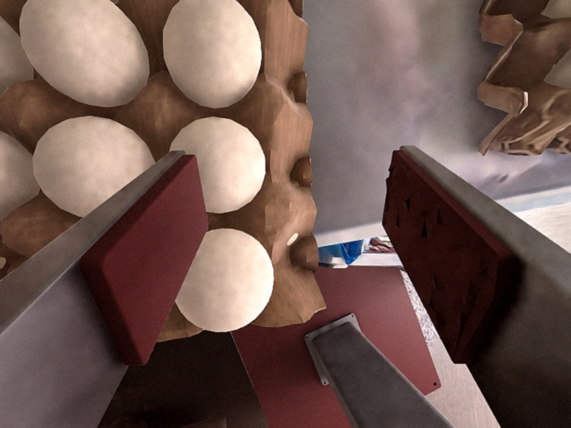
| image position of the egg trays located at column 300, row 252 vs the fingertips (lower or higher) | Lower. |
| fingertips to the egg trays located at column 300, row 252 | 0.2 in right, then 2.7 in down, then 2.6 in forward. |
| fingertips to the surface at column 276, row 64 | 0.3 in left, then 1.0 in up, then 4.0 in forward. |
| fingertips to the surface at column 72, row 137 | 3.0 in left, then 0.2 in up, then 1.2 in forward. |
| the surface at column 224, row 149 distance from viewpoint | 4.4 in. |
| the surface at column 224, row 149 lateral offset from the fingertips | 1.0 in left. |
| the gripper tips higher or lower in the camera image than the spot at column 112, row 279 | Higher. |
